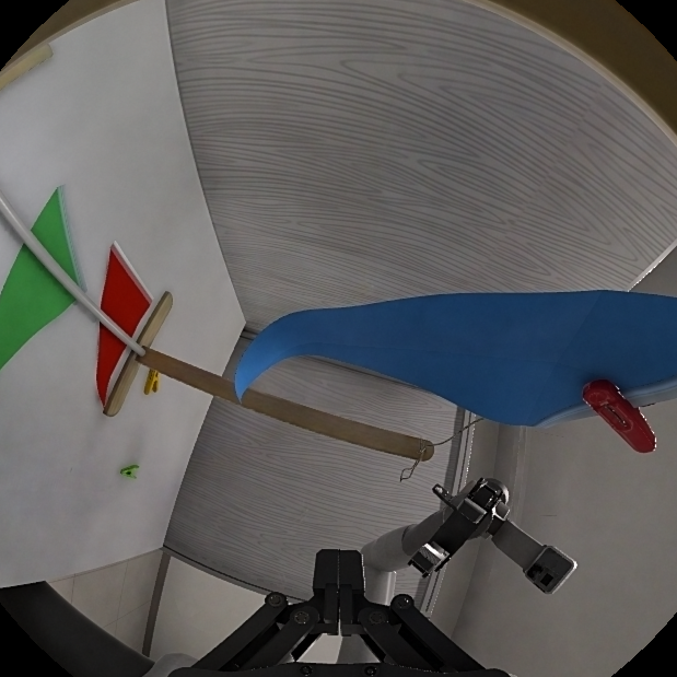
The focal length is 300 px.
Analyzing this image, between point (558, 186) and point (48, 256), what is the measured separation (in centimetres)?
56.4

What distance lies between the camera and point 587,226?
28.1cm

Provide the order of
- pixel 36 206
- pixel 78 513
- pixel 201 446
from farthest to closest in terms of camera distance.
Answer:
pixel 201 446
pixel 78 513
pixel 36 206

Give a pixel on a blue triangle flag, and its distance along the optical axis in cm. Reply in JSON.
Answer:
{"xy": [523, 352], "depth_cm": 9.2}

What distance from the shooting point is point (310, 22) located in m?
0.19

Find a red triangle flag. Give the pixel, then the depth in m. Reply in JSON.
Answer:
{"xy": [127, 305], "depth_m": 0.355}

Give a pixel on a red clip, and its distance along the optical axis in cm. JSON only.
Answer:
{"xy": [626, 424], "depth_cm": 7.8}

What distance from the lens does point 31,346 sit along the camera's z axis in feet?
0.65

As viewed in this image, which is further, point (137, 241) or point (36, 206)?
point (137, 241)

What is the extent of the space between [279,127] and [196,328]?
0.43 m

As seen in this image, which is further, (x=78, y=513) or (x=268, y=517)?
(x=268, y=517)

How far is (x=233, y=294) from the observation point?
723 mm

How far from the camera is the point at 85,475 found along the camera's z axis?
302 mm

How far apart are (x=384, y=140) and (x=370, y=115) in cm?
3.8

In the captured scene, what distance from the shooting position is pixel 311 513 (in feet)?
2.33

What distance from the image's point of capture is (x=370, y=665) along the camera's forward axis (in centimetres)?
4.3

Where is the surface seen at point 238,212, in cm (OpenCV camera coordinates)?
(-18.0, -22.7, 48.7)

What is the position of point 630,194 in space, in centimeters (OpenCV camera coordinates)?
(36.1, -17.8, 21.0)

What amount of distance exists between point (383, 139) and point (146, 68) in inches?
12.64

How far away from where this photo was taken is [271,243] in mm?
544
